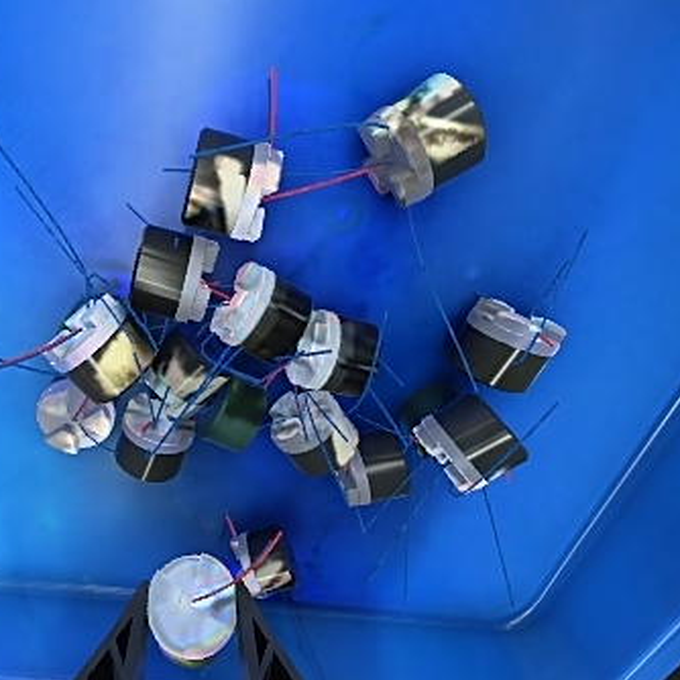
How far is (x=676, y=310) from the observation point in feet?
0.509

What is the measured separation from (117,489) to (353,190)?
0.365 ft

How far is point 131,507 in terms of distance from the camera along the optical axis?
0.431 ft

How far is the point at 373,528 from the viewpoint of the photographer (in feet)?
0.536

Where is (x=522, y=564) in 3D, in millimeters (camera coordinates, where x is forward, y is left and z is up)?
(190, -53, -82)

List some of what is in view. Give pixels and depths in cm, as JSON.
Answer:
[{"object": "small capped cylinder", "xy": [206, 615], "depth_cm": 8.6}]

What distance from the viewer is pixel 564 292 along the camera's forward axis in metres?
0.143

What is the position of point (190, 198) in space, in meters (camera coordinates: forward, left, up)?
(0.083, 0.032, 0.027)

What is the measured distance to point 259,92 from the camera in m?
0.097

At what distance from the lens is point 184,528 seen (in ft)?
0.463

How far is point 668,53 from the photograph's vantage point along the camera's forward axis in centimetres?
12.4

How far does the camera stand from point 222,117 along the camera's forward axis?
9.6 centimetres

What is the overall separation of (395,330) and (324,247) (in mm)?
31
